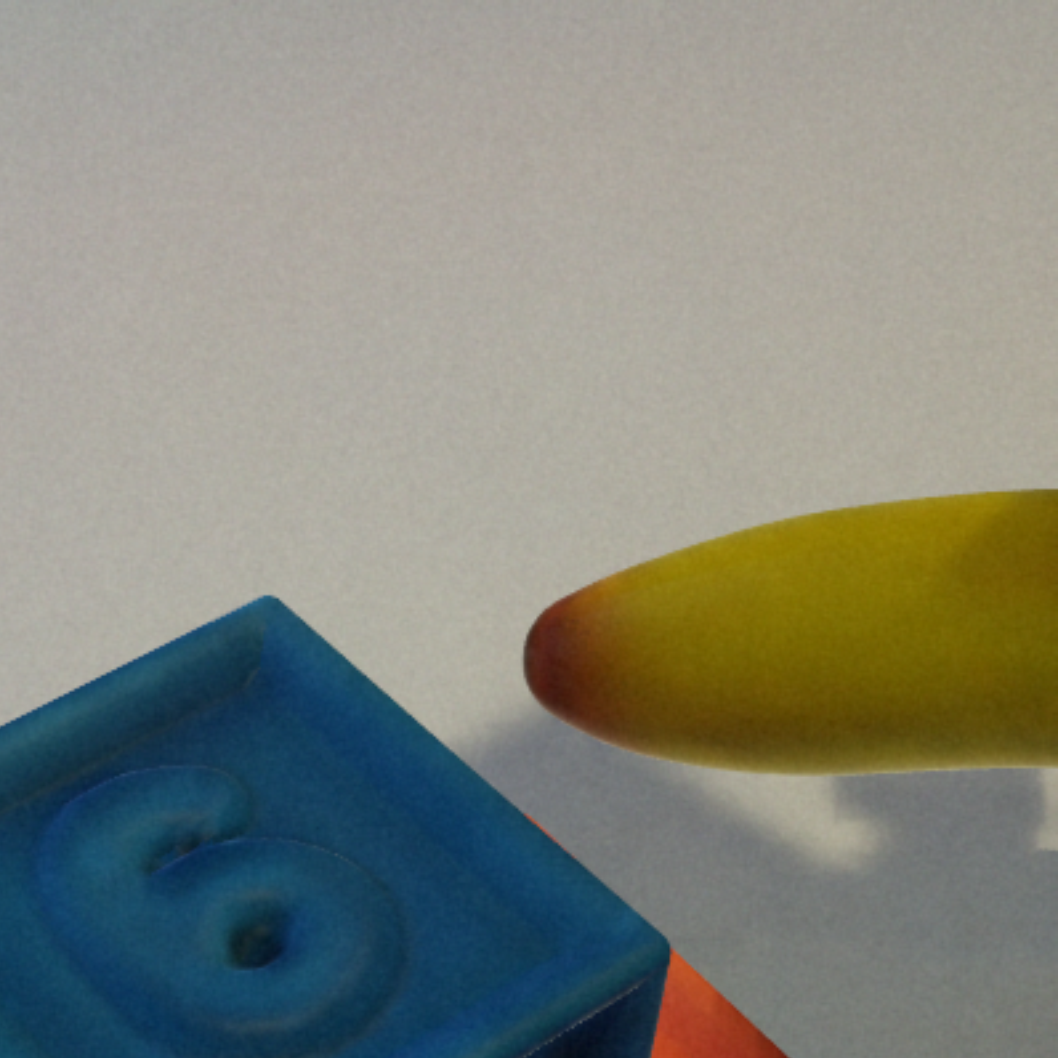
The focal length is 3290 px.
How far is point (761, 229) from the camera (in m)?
0.629
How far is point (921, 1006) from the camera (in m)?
0.487
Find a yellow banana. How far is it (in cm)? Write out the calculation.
Position in the image: (947, 644)
Edges: (787, 518), (797, 775)
Apparent size = sqrt((797 - 787)^2 + (775 - 518)^2) = 257 px
Real size ≈ 3.4 cm
Depth = focal length * real size / apparent size = 3290 * 3.4 / 257 = 43.5 cm
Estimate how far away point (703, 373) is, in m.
0.595
